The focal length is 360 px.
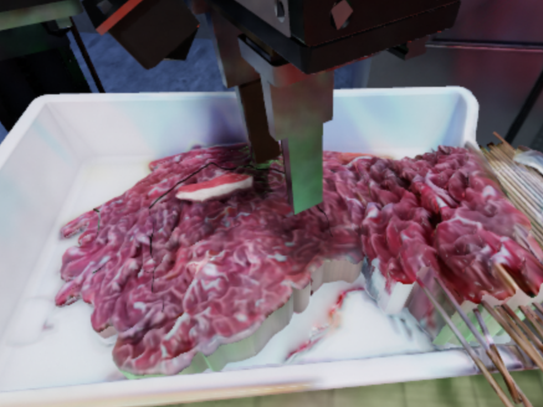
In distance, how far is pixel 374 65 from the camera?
101.7 cm

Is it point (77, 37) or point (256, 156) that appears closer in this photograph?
point (256, 156)

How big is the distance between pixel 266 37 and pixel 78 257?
25.5 cm

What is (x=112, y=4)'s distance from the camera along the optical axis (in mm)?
112

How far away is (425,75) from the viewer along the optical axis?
3.332 ft

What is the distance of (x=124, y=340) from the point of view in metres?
0.227

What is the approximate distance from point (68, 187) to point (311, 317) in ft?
0.785

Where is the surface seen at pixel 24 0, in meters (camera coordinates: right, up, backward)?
(-0.204, 0.170, -0.342)

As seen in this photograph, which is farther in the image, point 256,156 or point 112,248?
point 112,248

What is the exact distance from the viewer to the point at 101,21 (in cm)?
10.9

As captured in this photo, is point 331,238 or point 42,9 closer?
point 331,238

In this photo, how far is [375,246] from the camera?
24.0cm

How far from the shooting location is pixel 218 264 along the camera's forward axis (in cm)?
24.2

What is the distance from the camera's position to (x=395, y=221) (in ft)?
0.798

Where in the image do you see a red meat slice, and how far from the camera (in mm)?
[244,181], 286 mm

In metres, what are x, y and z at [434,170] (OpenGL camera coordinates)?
(0.133, 0.026, -0.281)

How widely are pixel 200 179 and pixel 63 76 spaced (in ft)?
1.607

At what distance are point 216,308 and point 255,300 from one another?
2.4cm
